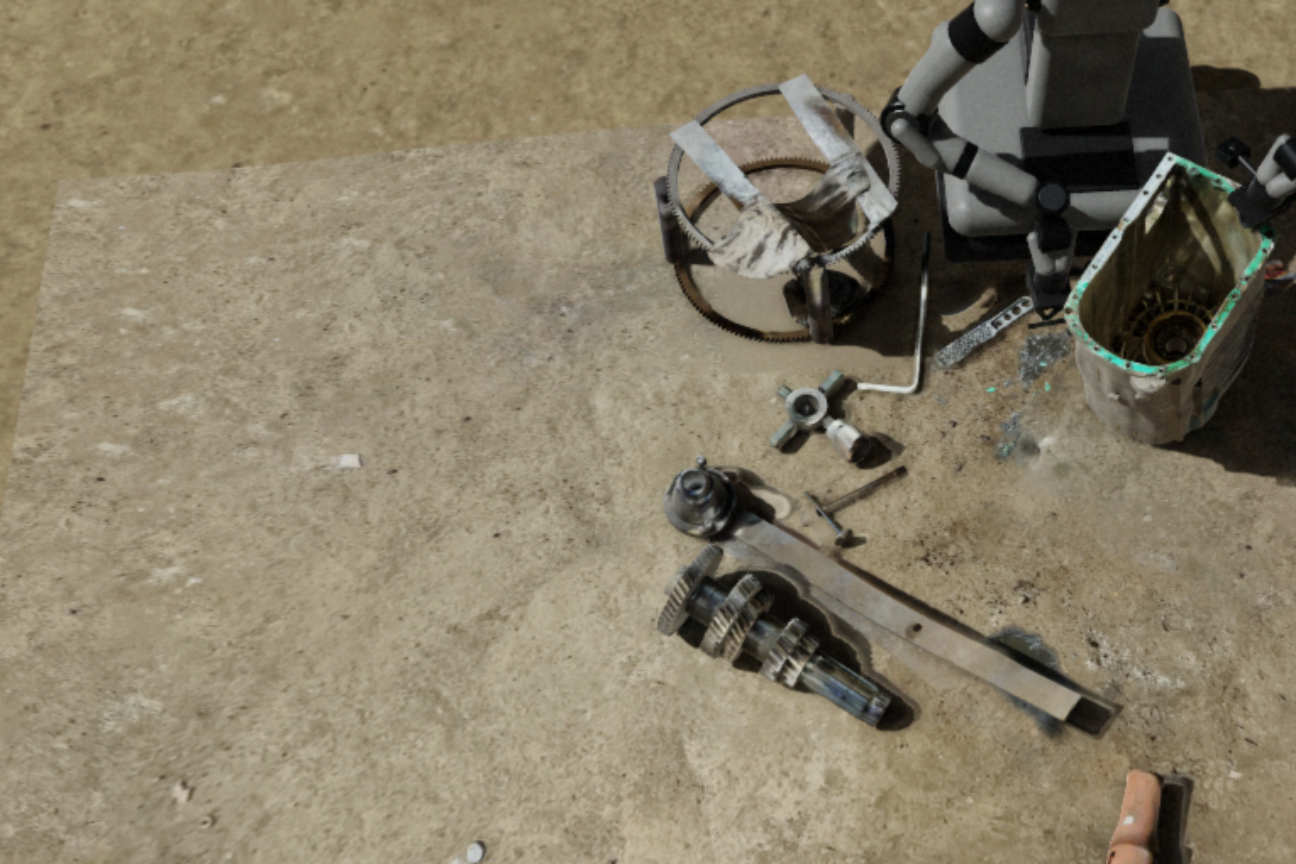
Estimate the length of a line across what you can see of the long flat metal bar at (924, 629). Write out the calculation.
True size ≈ 67.3 cm
Opposite edges: (730, 522), (1071, 711)
Size in the image = √((1071 - 730)² + (711 - 522)²) = 390 px
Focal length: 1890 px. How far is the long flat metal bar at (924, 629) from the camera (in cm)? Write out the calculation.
Depth = focal length · true size / size in the image = 1890 · 67.3 / 390 = 326.1 cm
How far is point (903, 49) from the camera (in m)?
3.813
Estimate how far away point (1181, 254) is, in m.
3.365
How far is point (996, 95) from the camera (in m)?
3.484
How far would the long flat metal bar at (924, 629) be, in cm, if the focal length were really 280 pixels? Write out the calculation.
Depth = focal length · true size / size in the image = 280 · 67.3 / 390 = 48.3 cm
